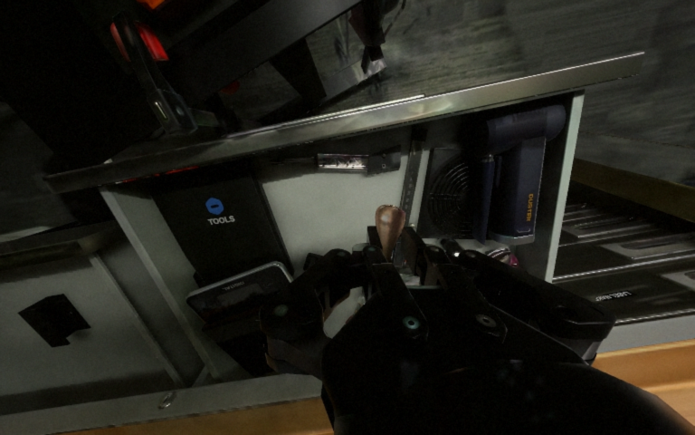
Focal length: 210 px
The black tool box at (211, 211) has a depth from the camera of two hundred sixty-eight millimetres.
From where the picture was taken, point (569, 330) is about seventy-six millimetres away.
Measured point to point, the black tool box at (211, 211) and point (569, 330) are three hundred twenty millimetres apart.
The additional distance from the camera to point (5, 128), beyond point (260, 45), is seven hundred fifty-seven millimetres.
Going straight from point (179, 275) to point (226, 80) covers two hundred sixty-one millimetres.
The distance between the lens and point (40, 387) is four hundred twenty-four millimetres.
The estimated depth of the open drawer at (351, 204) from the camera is two hundred ninety-nine millimetres.
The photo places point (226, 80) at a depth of two hundred twenty-five millimetres.
